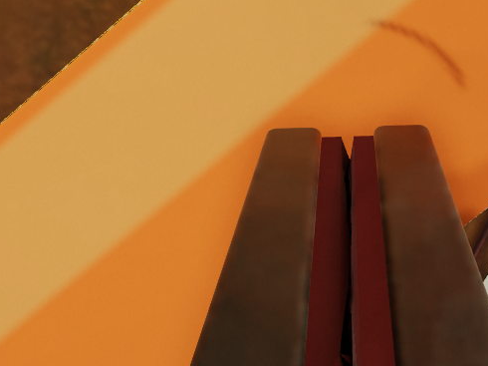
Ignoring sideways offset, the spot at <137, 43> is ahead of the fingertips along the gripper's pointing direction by two centimetres.
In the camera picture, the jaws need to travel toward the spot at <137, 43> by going up.
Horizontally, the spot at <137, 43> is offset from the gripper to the left.
